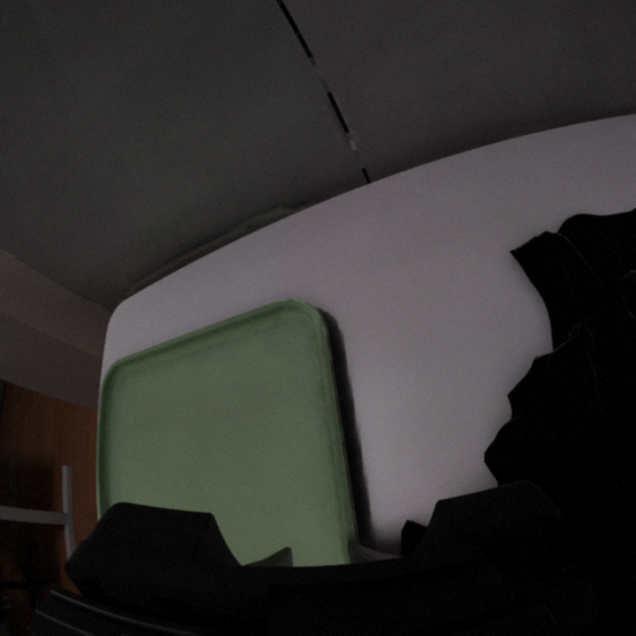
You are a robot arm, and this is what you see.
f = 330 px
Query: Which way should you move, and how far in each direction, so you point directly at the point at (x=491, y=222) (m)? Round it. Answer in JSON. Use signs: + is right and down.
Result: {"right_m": 0.13, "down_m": -0.16}
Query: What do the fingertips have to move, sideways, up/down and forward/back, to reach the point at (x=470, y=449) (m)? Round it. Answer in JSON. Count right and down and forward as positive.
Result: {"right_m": 0.09, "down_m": -0.03, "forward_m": 0.04}
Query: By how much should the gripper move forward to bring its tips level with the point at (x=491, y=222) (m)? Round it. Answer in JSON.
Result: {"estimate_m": 0.11}
